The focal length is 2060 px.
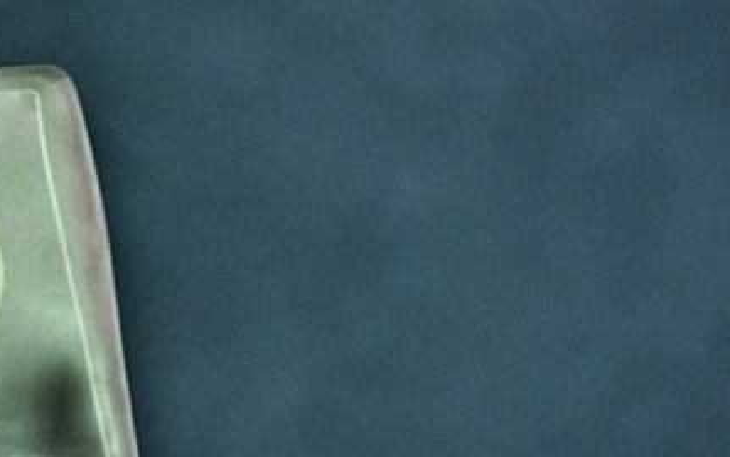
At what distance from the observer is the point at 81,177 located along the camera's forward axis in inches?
10.45

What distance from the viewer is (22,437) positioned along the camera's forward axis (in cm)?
26.1

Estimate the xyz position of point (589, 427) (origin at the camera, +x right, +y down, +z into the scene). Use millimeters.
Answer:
(32, 28, 297)

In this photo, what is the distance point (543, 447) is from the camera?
0.296 m

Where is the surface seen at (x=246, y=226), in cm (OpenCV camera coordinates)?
(-1.7, 0.0, 28.9)

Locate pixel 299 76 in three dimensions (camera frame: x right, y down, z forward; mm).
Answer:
(-9, -21, 289)

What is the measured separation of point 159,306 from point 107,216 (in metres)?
0.015

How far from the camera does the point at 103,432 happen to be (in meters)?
0.263

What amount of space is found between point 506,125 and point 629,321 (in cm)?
3.3

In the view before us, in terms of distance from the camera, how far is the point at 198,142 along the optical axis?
288 mm

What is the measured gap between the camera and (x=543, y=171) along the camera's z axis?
0.294 meters

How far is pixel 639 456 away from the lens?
0.977 feet

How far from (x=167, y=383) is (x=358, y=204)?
37 millimetres

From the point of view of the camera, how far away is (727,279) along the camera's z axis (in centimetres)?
29.9

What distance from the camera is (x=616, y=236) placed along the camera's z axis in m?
0.296
